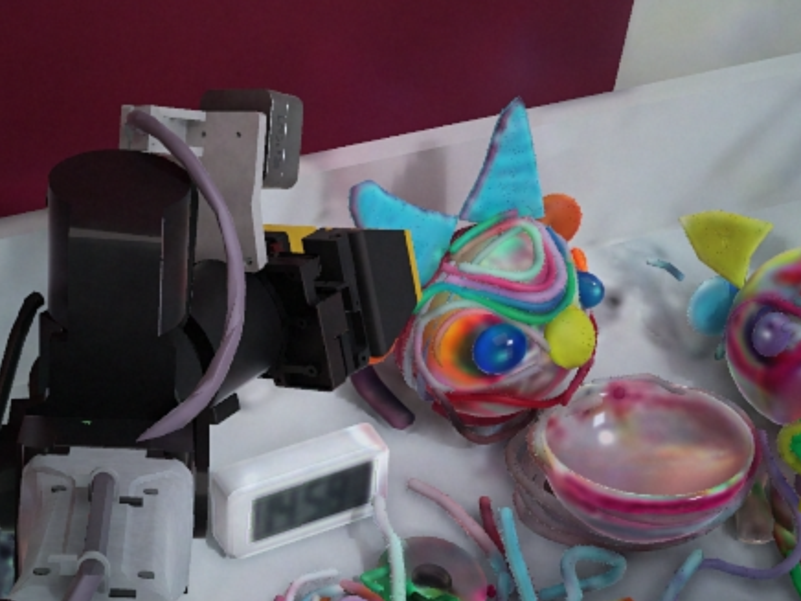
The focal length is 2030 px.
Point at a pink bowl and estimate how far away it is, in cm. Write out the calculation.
Location: (684, 443)
Edges: (505, 462), (760, 462)
Span in the image = 760 - 505 = 255 px
True span ≈ 12.6 cm
Depth = focal length × true span / span in the image = 2030 × 12.6 / 255 = 100.3 cm
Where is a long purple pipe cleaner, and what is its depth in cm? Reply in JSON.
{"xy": [763, 576], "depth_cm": 98.6}
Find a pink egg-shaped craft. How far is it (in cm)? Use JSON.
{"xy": [783, 313], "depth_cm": 104.3}
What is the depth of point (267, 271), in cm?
88.6
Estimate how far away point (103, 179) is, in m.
0.805
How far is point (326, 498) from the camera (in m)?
0.995
